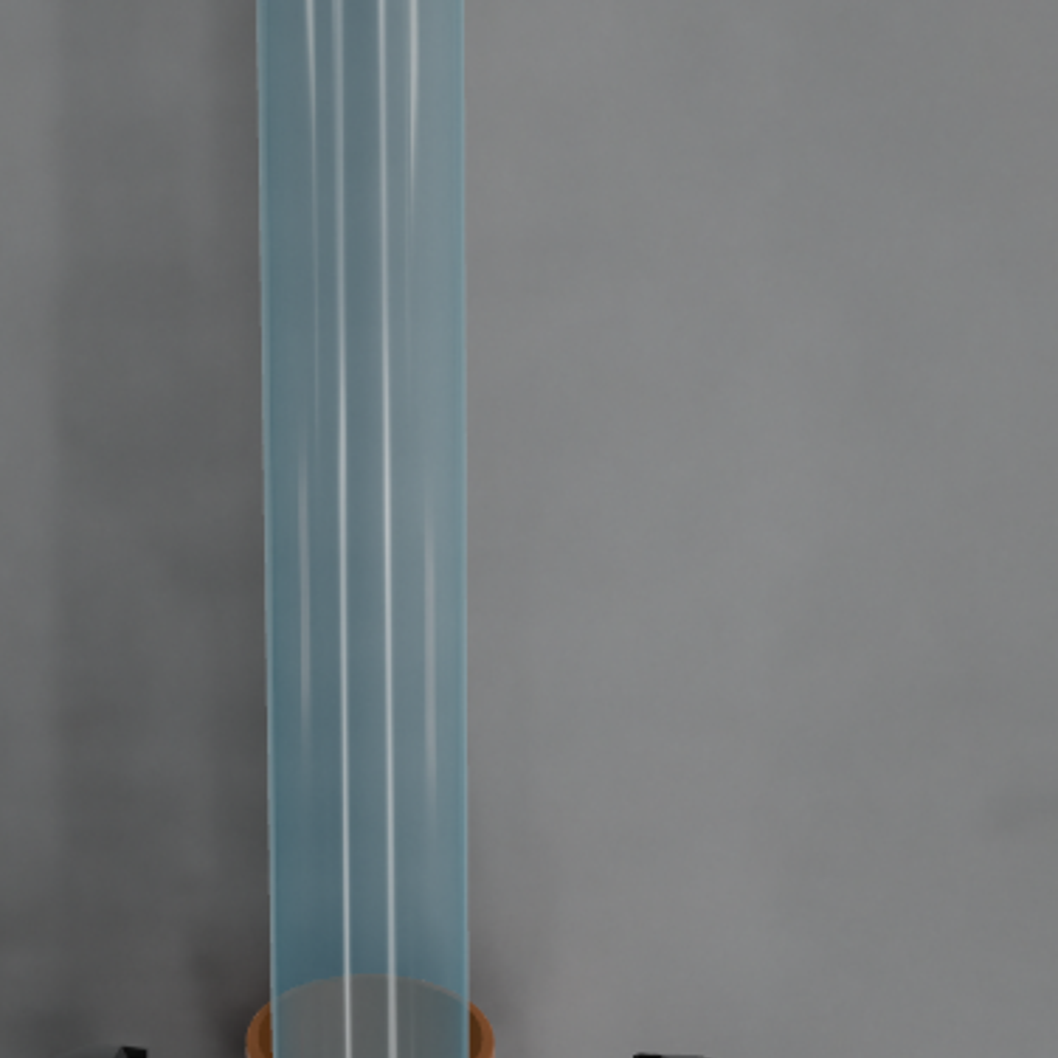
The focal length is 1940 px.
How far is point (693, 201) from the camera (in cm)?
15.2
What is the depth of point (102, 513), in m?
0.158
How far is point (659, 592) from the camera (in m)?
0.163
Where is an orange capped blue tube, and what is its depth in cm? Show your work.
Pixel: (327, 415)
Opposite edges: (264, 499), (466, 498)
Size in the image = sqrt((466 - 264)**2 + (499 - 498)**2) = 202 px
Physical size ~ 1.5 cm
Depth = focal length * physical size / size in the image = 1940 * 1.5 / 202 = 14.4 cm
